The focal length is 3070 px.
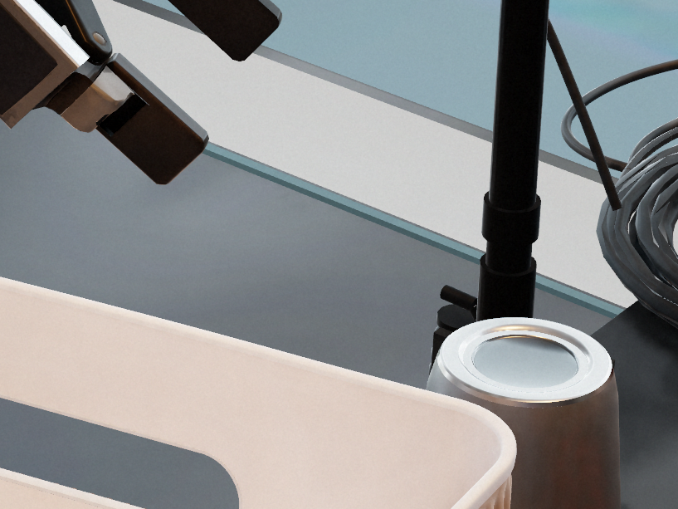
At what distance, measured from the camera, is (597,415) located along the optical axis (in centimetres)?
97.7

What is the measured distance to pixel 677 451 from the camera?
42.72 inches

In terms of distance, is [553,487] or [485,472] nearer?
[485,472]

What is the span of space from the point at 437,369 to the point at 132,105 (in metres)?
0.150

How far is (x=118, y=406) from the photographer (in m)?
0.888

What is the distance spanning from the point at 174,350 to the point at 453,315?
0.945 ft

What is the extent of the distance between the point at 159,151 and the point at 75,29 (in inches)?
1.75

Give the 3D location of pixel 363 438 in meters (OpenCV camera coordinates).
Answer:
(0.007, 0.051, 0.846)

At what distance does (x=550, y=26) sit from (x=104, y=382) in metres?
0.345

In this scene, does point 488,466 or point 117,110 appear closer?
point 488,466

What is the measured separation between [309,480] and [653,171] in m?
0.421

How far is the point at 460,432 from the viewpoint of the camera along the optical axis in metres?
0.828

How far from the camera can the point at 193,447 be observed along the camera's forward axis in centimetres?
87.9

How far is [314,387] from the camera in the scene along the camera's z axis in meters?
0.848

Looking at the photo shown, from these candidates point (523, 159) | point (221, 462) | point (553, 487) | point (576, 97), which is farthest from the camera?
point (576, 97)

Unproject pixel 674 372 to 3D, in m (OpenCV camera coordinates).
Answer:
(0.124, 0.044, 1.135)

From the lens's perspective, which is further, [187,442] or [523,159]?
[523,159]

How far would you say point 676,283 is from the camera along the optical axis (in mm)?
1167

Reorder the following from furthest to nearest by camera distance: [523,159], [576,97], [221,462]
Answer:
[576,97], [523,159], [221,462]

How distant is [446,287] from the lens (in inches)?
44.93

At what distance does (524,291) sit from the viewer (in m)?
1.115

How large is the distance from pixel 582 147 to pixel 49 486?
435mm

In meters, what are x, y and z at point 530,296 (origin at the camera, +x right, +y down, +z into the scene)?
(0.070, 0.015, 1.119)
